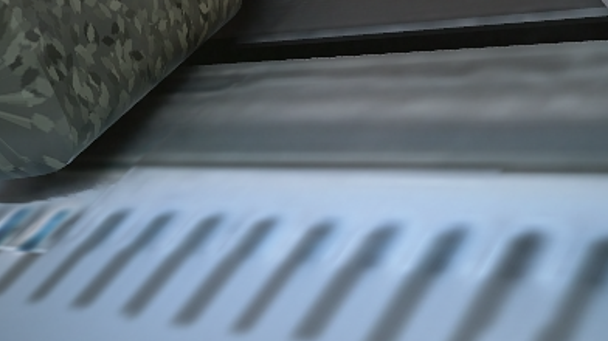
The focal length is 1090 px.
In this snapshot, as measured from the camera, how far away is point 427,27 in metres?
0.205

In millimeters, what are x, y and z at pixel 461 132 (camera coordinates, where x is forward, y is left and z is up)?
(161, -23, 6)

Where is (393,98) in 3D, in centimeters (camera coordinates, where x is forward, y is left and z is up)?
(17.8, -1.5, 1.2)

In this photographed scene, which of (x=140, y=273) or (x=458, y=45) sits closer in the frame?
(x=140, y=273)

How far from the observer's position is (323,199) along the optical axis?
0.530 ft

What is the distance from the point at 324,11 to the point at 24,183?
0.071 metres

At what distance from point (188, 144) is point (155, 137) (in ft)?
0.035

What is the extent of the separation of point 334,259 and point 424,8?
79mm

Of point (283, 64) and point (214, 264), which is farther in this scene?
point (283, 64)

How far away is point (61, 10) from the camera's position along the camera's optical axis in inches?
7.40

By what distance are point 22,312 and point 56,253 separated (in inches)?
0.55

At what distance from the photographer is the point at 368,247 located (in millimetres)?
147

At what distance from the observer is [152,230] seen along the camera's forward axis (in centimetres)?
17.5

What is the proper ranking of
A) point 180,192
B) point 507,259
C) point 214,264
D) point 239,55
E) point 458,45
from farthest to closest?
point 239,55, point 458,45, point 180,192, point 214,264, point 507,259

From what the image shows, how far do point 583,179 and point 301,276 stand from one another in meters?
0.040

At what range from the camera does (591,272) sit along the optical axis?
0.409 feet

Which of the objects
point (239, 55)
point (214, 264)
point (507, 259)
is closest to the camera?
point (507, 259)

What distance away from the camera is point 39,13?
7.24 inches

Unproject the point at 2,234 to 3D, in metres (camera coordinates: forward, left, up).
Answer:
(0.196, 0.053, -0.011)

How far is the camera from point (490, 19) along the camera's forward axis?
0.644ft

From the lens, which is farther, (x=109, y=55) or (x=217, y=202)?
(x=109, y=55)

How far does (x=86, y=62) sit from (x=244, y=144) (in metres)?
0.032

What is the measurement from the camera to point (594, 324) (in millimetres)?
118
